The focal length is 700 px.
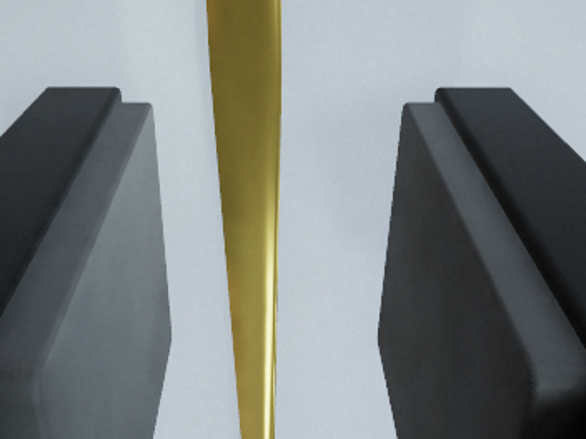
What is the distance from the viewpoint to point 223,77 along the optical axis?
0.224 ft

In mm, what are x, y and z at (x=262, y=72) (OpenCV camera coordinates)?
(-3, -14, 68)

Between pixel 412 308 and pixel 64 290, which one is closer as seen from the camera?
pixel 64 290

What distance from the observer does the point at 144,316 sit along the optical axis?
57 millimetres

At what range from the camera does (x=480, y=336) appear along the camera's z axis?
0.04 m

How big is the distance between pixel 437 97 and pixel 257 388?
1.62 inches

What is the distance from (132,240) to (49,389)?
2.1cm

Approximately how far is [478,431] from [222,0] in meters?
0.04

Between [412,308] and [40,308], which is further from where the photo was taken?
[412,308]

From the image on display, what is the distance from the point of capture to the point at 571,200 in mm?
44

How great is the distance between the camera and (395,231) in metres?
0.07

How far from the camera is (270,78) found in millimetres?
68

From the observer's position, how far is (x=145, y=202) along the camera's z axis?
5.8 cm

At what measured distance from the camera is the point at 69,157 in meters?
0.05

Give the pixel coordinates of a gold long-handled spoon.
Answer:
[245,202]

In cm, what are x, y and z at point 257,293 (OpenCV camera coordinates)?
(-0.4, 0.8, 7.8)
